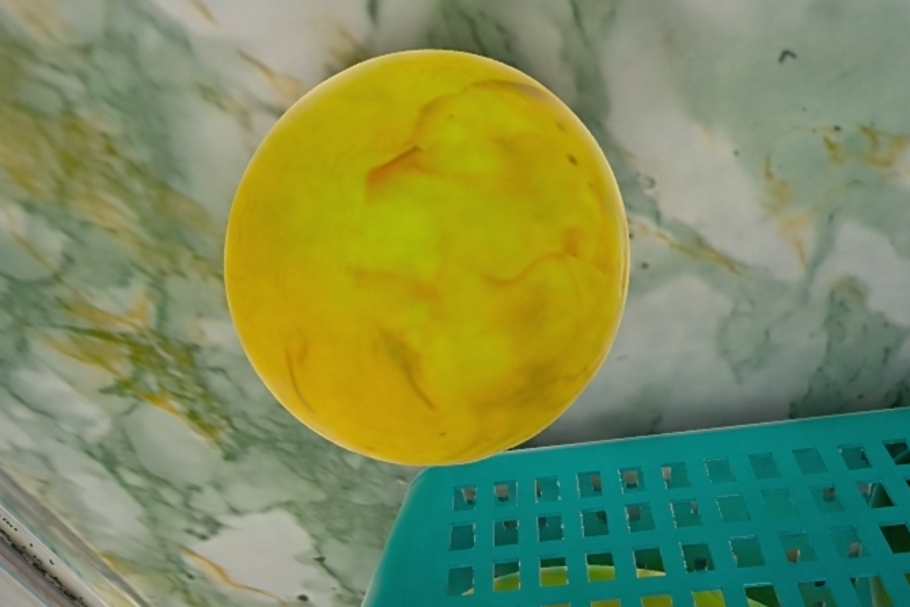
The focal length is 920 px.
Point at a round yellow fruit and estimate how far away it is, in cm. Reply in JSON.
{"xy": [477, 213], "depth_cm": 13.1}
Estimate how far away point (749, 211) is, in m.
0.20
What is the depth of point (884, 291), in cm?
21.6
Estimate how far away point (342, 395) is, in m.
0.14
